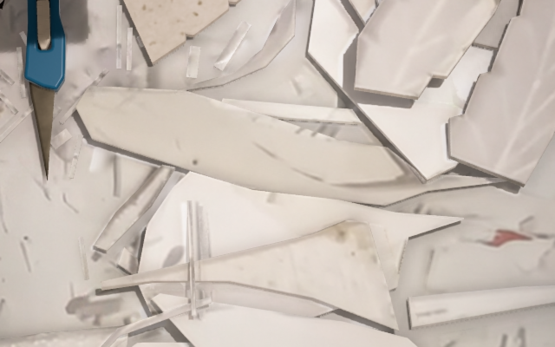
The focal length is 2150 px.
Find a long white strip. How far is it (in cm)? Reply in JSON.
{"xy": [438, 306], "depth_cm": 140.3}
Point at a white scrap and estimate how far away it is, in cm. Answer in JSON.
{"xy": [124, 218], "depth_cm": 140.5}
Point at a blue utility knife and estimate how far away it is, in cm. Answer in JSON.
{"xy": [42, 82], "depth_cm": 140.7}
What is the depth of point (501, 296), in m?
1.405
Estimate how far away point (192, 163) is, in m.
1.408
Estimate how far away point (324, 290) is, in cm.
139.4
